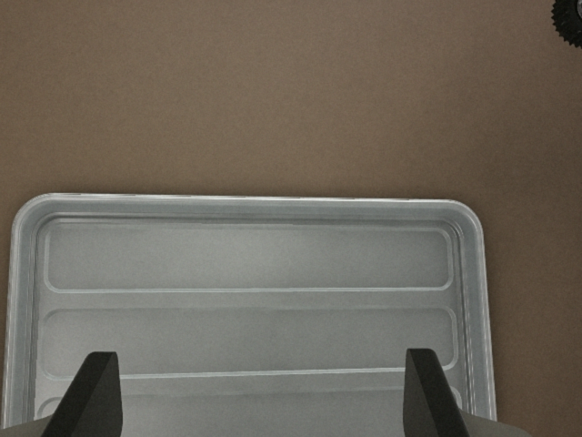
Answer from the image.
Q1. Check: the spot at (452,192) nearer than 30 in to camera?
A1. Yes

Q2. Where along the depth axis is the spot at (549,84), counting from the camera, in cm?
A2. Approx. 40.6 cm

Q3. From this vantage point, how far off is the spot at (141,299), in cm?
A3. Approx. 34.1 cm

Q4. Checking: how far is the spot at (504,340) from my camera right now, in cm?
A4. Approx. 37.2 cm

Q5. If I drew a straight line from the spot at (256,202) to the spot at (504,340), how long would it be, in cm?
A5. Approx. 15.4 cm

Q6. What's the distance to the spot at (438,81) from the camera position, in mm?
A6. Approx. 394 mm

